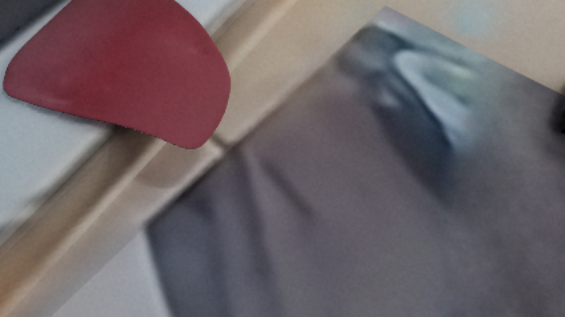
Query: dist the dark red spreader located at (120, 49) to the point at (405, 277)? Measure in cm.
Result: The distance is about 22.6 centimetres.
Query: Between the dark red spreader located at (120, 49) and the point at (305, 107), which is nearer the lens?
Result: Closer: the dark red spreader located at (120, 49)
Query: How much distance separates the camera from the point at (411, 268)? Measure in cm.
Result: I'd say 37.1 centimetres.
